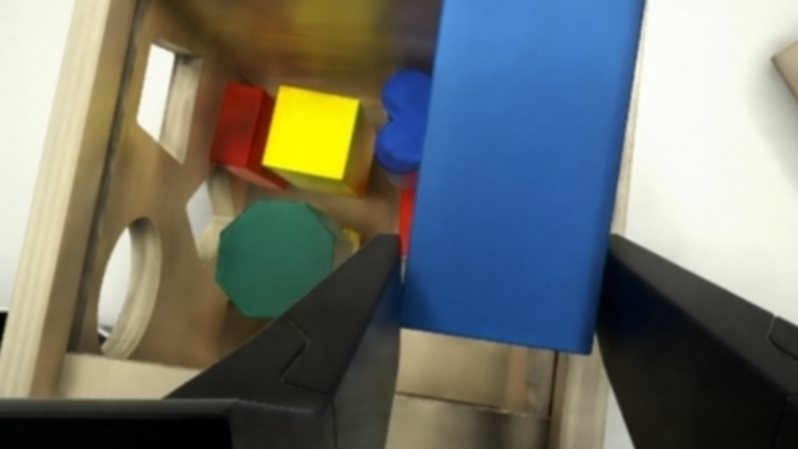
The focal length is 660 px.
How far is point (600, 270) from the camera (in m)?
0.098
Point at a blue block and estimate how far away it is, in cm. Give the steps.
Pixel: (480, 190)
Edge pixels: (424, 128), (621, 157)
Apparent size = sqrt((621 - 424)**2 + (157 - 128)**2) = 199 px
Physical size ~ 3.0 cm
Depth = focal length * physical size / apparent size = 660 * 3.0 / 199 = 9.9 cm
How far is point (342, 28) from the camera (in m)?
0.198
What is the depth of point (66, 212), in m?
0.156
